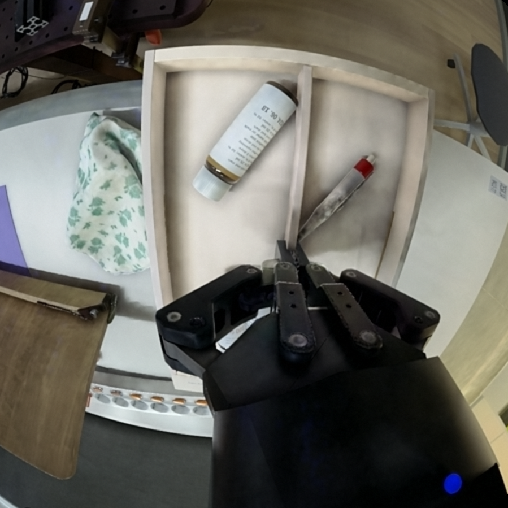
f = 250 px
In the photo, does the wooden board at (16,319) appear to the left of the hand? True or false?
true

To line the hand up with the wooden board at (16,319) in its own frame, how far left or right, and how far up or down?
Move the gripper 38.0 cm left and 12.6 cm down.

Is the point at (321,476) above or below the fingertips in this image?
In the image, the point at (321,476) is below the fingertips.

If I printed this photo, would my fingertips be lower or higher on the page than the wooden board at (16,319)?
In the photo, the fingertips appear higher than the wooden board at (16,319).

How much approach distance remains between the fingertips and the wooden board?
That'd be 2.7 cm.

